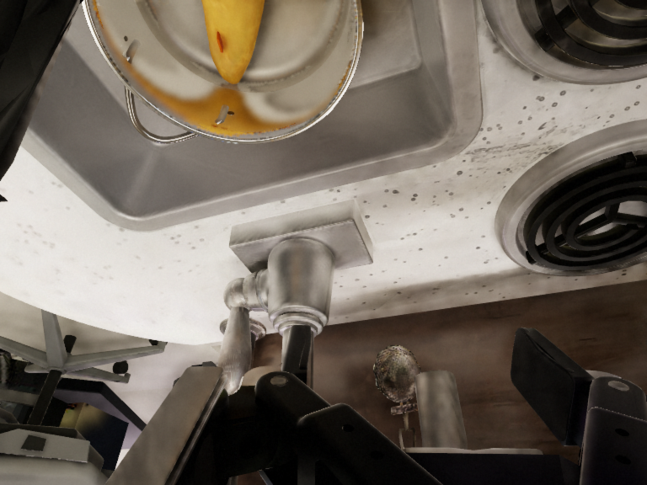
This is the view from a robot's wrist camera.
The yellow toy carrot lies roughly 18.3 centimetres from the fingertips.
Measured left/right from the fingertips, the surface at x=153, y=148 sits 16.2 centimetres left.
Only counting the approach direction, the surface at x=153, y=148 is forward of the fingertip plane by 18.3 centimetres.
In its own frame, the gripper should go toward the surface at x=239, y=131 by 8.2 centimetres left and 8.0 centimetres up.
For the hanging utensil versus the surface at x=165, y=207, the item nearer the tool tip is the hanging utensil.
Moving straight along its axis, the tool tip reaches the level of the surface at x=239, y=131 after 10.8 centimetres.
